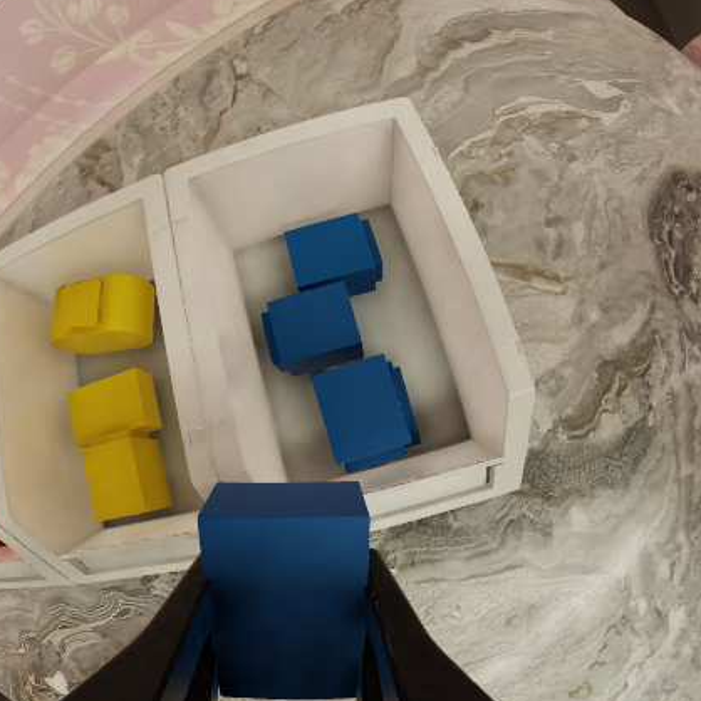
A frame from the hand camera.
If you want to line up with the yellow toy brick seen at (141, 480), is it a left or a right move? Left
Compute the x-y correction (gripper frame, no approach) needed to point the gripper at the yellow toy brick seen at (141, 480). 7.9cm to the left, then 6.3cm down
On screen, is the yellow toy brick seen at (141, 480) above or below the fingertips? Above
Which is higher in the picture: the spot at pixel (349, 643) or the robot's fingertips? The robot's fingertips
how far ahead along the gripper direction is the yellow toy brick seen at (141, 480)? Approx. 9.6cm
